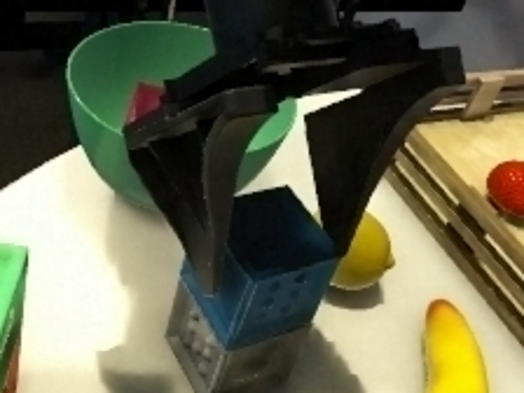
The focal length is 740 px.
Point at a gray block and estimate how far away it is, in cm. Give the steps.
Pixel: (232, 370)
Opposite edges: (163, 335), (290, 377)
Span in pixels = √((290 − 163)² + (377 − 335)²) = 134 px
Real span ≈ 7.7 cm
Distance = focal length × real span ÷ span in pixels = 740 × 7.7 ÷ 134 = 42.5 cm
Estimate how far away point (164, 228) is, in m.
0.498
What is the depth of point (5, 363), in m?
0.326
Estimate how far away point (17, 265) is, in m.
0.309
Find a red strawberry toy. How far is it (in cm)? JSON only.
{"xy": [508, 190], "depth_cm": 58.7}
